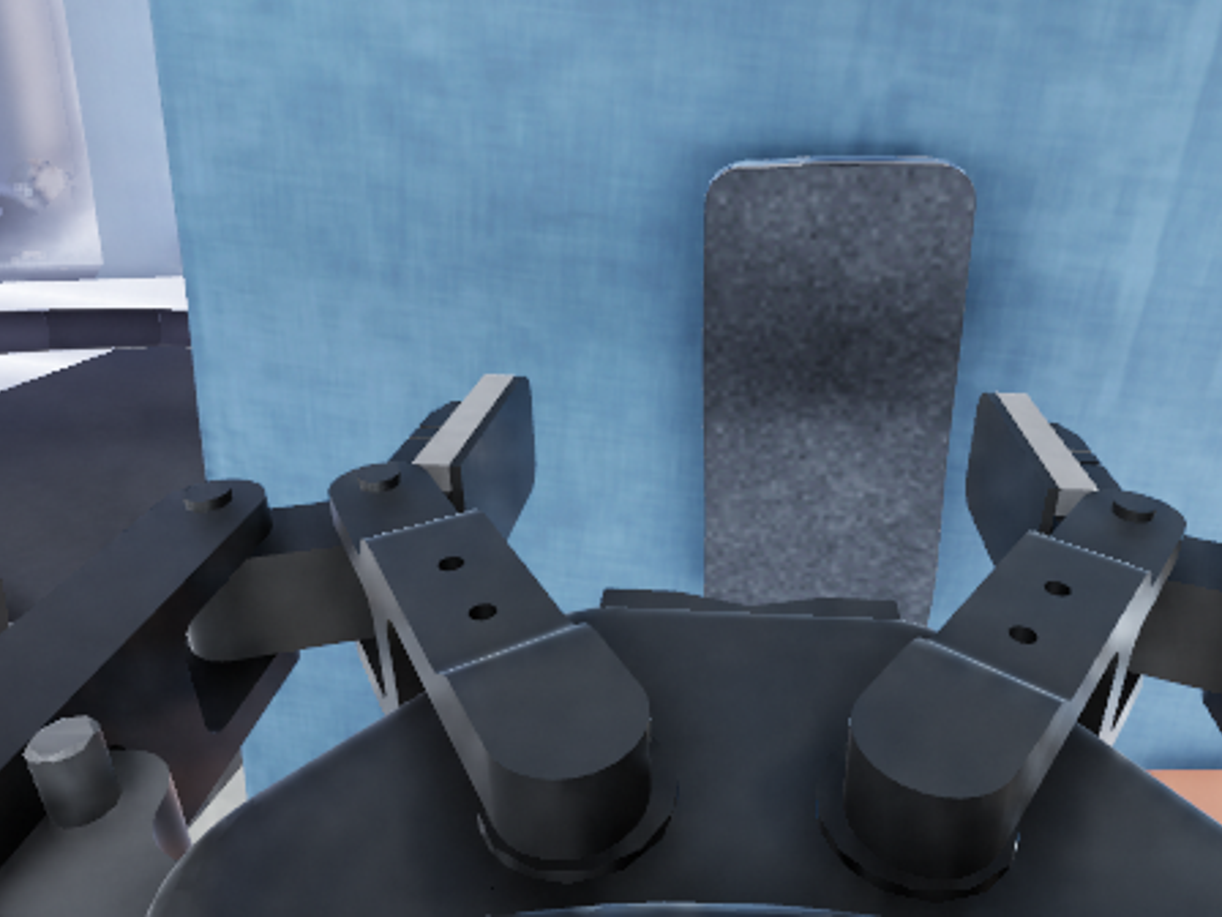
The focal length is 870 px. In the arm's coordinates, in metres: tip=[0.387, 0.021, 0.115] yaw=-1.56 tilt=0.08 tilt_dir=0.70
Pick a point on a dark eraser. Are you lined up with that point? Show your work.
Dark eraser: pixel (841, 435)
Going straight down, the gripper lands at: (759, 375)
Offset right in the image ≈ 0.019 m
Offset up in the image ≈ -0.012 m
Image right, in the arm's axes = (cos(yaw), sin(yaw)) = (cos(-1.56), sin(-1.56)) = (0.011, -1.000)
Image up, in the arm's axes = (-sin(yaw), cos(yaw)) = (1.000, 0.011)
Move = offset right · image right + offset up · image up = 0.019 · (0.011, -1.000) + (-0.012) · (1.000, 0.011) = (-0.012, -0.019) m
New position = tip + move = (0.387, 0.021) + (-0.012, -0.019) = (0.375, 0.002) m
Length of the move = √((-0.012)² + (-0.019)²) = 0.022 m
Lined up (within 0.02 m)? 0.022 ≥ 0.02, so no
